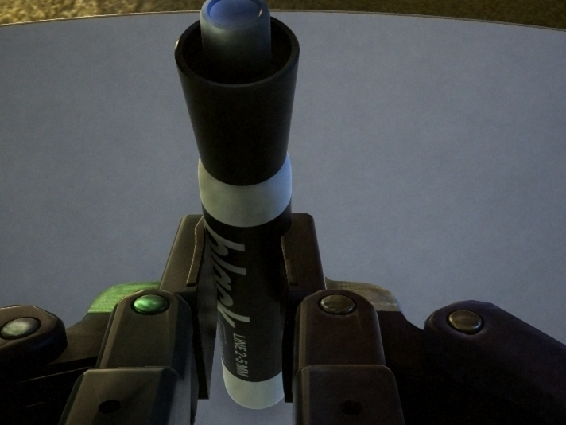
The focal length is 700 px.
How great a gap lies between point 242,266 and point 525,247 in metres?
0.152

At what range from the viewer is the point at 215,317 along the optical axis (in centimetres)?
14.4

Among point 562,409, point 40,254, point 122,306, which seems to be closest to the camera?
point 562,409

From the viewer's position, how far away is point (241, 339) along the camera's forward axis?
16.1 cm

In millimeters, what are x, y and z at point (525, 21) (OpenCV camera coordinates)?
(471, -369, 1369)

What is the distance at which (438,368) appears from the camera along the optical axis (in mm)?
100

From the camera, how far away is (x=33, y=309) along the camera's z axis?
4.18 inches

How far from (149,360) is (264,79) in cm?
4.3

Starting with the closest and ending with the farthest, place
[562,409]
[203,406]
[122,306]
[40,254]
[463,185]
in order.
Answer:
[562,409], [122,306], [203,406], [40,254], [463,185]

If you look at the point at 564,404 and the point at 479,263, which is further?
the point at 479,263

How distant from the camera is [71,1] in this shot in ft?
4.440

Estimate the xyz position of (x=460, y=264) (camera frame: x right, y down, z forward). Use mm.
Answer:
(63, 18, 251)

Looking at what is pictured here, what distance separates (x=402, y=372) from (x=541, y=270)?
0.549 ft

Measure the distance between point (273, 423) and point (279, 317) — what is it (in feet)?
0.241

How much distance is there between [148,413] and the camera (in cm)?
7.8

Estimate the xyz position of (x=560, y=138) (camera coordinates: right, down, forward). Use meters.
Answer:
(0.111, -0.030, 0.284)

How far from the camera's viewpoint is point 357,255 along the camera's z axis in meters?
0.251

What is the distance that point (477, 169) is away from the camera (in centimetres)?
27.4

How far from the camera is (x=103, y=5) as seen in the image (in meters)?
1.352

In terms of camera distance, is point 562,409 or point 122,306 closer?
point 562,409

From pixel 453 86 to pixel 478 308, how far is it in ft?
0.681

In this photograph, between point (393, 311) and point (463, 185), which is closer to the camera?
point (393, 311)

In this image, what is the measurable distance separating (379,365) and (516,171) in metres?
0.207
